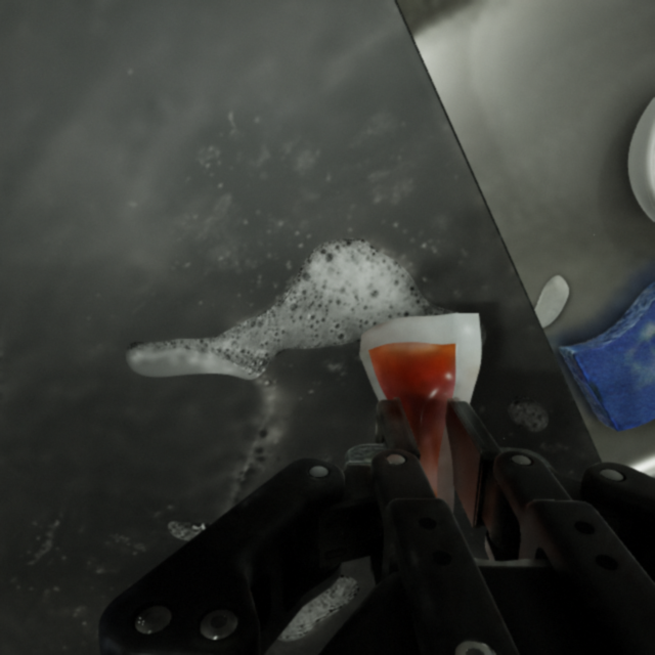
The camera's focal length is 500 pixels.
Looking at pixel (x=311, y=558) and pixel (x=590, y=93), the one further back is pixel (x=590, y=93).
From the lens, pixel (x=4, y=404) is about 21.5 cm away.
Seen from the camera, pixel (x=67, y=298) lies at a depth of 20.3 cm.
Of pixel (x=611, y=630) and pixel (x=450, y=86), the one with the larger depth is pixel (x=450, y=86).
The range from the camera to pixel (x=438, y=486) is 16.0 cm.
Measured in 3D, the distance from pixel (x=438, y=486) to pixel (x=611, y=630) is 9.1 cm.
